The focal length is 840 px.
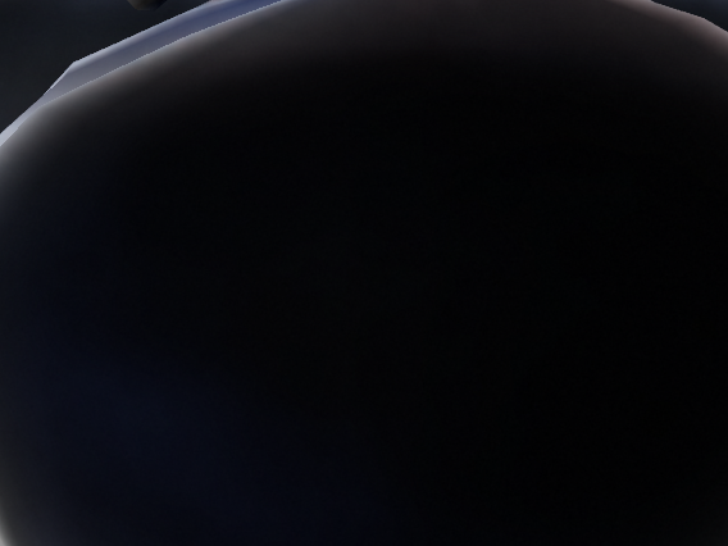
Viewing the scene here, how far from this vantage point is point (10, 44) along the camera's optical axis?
10.4 cm

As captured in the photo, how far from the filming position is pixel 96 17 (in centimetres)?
10.3

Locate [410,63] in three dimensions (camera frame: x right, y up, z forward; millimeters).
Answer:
(2, 10, 38)

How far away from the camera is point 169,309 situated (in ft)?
0.116

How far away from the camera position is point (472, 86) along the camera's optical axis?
0.123 ft

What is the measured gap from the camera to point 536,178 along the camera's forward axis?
0.035m

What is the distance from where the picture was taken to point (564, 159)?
3.6 centimetres

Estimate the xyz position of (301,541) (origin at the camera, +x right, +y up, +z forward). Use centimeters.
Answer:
(-0.3, -1.2, 3.7)

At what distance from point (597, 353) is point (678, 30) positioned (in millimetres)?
22

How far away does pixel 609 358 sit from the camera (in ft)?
0.114

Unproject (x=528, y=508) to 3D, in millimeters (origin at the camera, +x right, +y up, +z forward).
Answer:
(7, -10, 36)

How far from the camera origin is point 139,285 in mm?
36

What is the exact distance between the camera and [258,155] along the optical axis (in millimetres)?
35
